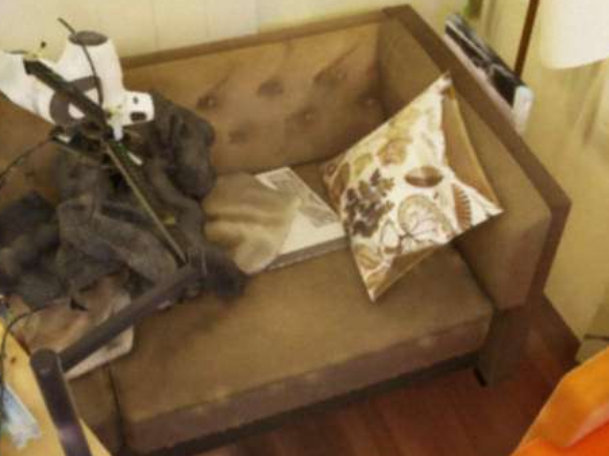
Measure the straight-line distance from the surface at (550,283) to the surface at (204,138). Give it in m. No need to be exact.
1.1
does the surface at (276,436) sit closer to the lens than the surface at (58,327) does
no
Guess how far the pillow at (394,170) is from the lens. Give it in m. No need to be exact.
1.8
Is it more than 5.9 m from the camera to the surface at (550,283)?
no
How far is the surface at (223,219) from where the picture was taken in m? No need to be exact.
2.0
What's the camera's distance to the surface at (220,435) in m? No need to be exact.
1.9
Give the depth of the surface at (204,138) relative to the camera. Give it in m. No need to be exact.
1.9
